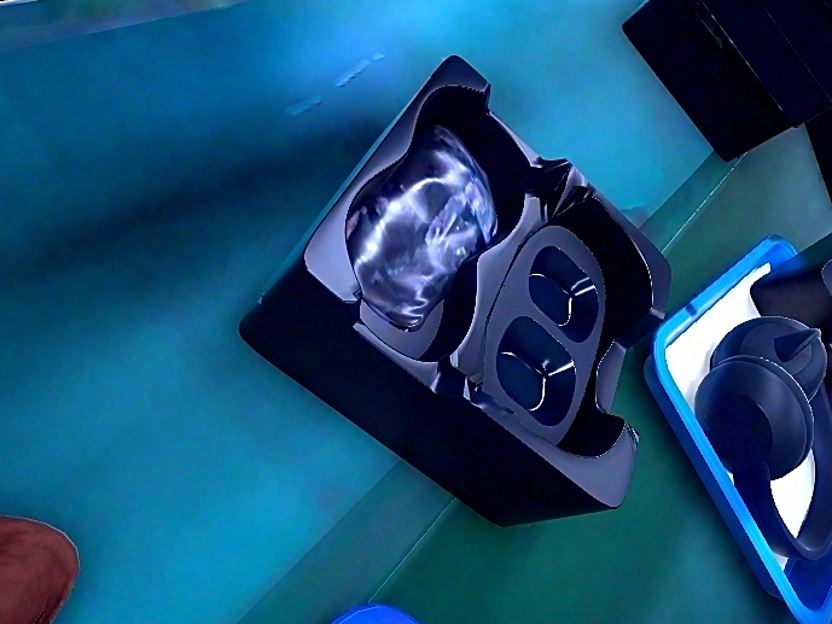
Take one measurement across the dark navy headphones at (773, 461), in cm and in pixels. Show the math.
Real size: about 19.0 cm
Edge pixels: (748, 319), (790, 558)
Size in the image = sqrt((790 - 748)^2 + (558 - 319)^2) = 243 px
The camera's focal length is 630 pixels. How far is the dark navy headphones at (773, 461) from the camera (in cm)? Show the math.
Distance = focal length * real size / size in the image = 630 * 19.0 / 243 = 49.3 cm
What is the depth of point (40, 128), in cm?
31.0
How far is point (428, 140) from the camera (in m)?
0.386
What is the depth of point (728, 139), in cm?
72.3
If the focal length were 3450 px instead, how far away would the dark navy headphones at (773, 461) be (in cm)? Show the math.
Distance = focal length * real size / size in the image = 3450 * 19.0 / 243 = 269.8 cm
